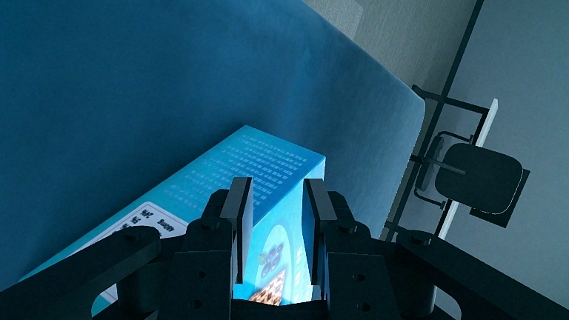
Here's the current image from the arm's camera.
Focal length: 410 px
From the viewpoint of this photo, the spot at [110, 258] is 9.5 centimeters away.
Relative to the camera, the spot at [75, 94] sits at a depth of 14.6 centimeters.
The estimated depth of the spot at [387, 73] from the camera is 44.8 centimeters.
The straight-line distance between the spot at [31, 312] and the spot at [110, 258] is 2.0 centimeters.
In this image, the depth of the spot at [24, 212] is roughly 14.5 centimeters.
